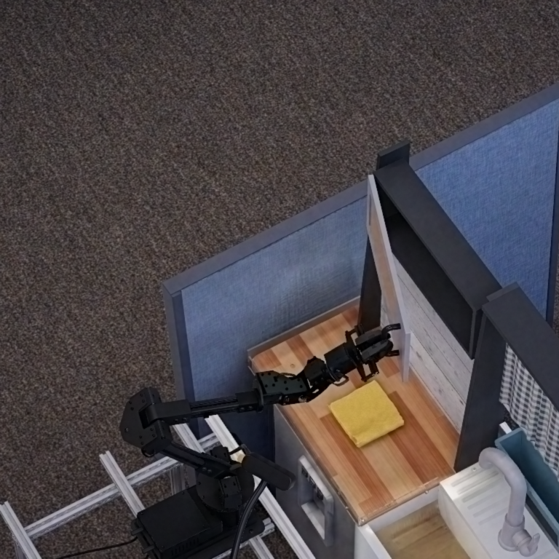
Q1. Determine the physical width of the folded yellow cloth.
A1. 0.10 m

